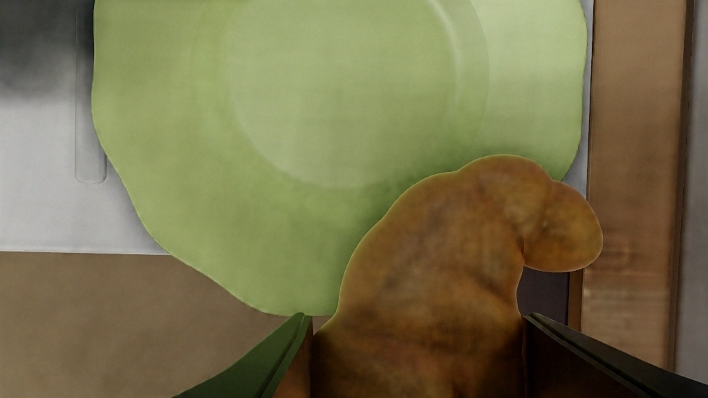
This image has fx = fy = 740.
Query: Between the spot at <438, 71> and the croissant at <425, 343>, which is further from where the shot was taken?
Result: the spot at <438, 71>
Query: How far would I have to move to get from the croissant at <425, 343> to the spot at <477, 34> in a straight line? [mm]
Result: 71 millimeters
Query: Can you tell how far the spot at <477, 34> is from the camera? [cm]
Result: 15 centimeters
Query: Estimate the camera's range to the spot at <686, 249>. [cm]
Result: 15 centimeters
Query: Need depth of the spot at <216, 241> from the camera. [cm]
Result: 15 centimeters
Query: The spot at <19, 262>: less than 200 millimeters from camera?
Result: no
